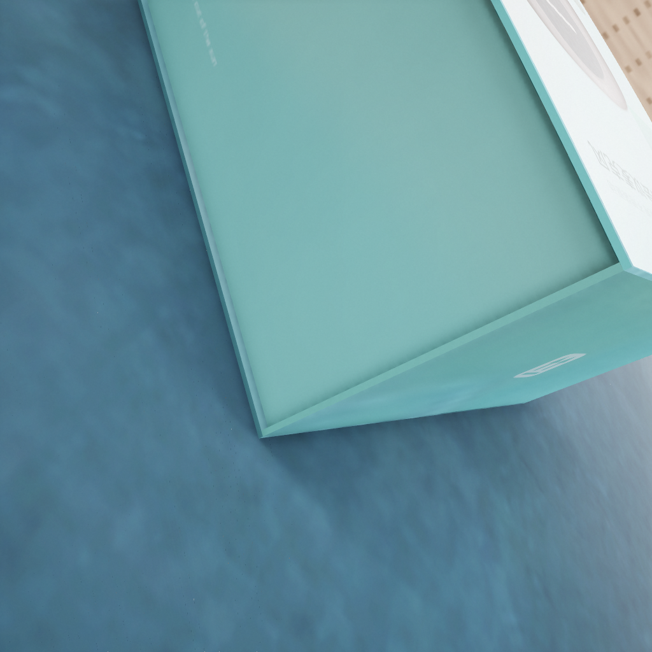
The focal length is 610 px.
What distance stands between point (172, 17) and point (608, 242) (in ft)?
0.521

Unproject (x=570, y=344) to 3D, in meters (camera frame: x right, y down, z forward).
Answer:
(0.065, 0.005, 0.164)

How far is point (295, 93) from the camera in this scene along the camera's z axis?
0.531 feet

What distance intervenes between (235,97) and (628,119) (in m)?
0.124

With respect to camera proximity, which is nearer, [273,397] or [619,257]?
[619,257]

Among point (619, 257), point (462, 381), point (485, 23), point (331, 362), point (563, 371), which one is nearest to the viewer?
point (619, 257)

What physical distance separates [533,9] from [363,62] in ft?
0.146

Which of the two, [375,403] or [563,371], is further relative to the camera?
[563,371]

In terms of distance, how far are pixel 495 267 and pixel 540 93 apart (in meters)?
0.034

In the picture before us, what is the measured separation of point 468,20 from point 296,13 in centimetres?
5.4

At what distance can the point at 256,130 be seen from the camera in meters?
0.171

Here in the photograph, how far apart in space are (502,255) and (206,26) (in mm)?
124

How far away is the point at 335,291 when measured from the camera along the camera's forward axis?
15.0 centimetres

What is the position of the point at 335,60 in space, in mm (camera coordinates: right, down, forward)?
(2, -66, 153)

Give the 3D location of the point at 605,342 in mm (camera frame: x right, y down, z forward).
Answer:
(82, 5, 181)

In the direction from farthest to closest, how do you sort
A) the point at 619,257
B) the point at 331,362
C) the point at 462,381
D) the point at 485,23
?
the point at 462,381 > the point at 331,362 > the point at 485,23 > the point at 619,257

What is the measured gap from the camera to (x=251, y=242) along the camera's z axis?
0.170 m

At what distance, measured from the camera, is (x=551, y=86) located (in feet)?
0.395

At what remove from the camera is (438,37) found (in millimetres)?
134

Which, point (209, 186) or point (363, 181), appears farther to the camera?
point (209, 186)

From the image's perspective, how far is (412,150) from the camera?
137 millimetres

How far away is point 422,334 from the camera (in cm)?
13.4

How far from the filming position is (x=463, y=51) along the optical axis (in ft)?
0.428
